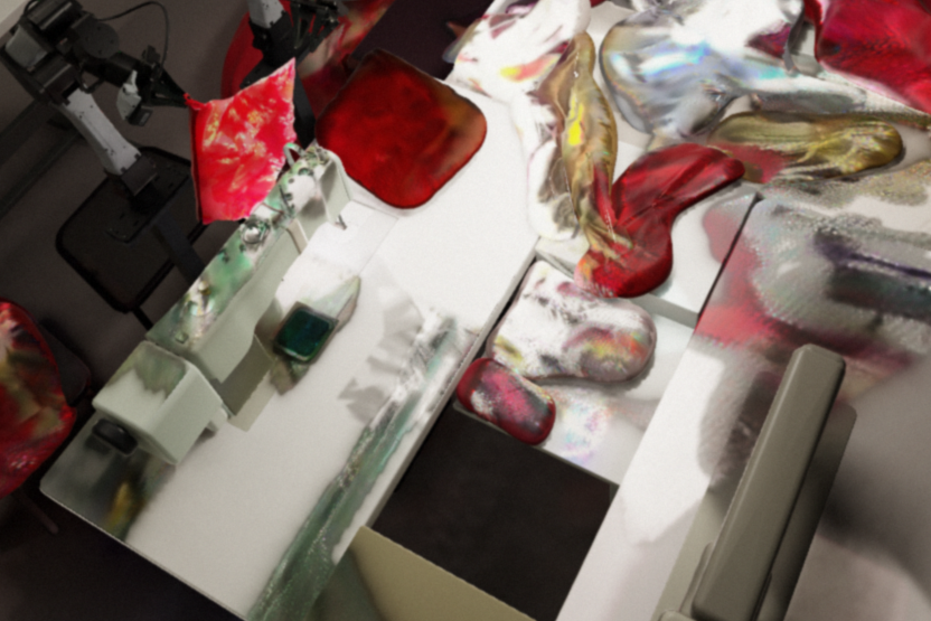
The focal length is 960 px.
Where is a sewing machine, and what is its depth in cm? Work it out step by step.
Position in the image: (222, 331)
Opposite edges: (144, 450), (347, 179)
Apparent size = √((347 − 144)² + (450 − 179)²) = 339 px
Physical size ≈ 59.7 cm
Depth = focal length × physical size / apparent size = 960 × 59.7 / 339 = 169.1 cm
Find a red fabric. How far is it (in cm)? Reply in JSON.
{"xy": [248, 119], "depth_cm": 175.3}
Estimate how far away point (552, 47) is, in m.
2.13
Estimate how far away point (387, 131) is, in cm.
202.9
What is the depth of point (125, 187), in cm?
191.6
